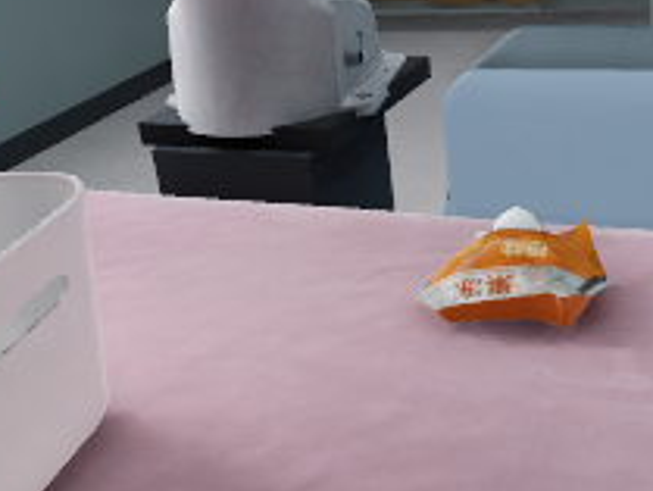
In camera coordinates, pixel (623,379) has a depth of nineteen inches.
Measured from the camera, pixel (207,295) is twenty-five inches away.
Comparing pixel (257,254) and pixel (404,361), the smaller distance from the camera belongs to pixel (404,361).
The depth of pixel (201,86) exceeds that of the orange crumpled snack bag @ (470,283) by twelve inches.
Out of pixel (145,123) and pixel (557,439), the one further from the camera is pixel (145,123).
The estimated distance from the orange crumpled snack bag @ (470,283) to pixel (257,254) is six inches.
